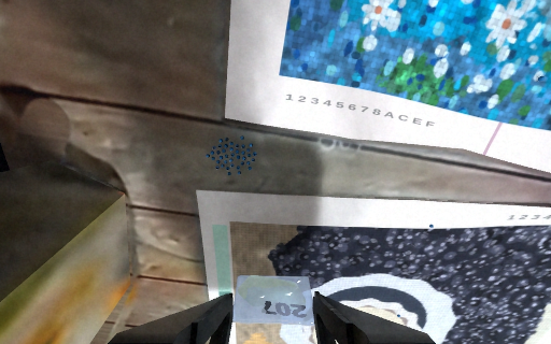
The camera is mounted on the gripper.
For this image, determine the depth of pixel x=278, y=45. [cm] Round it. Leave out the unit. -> 12
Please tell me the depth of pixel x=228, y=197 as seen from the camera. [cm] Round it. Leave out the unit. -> 16
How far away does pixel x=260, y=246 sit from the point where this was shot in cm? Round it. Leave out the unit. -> 18
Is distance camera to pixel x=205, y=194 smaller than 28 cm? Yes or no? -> Yes
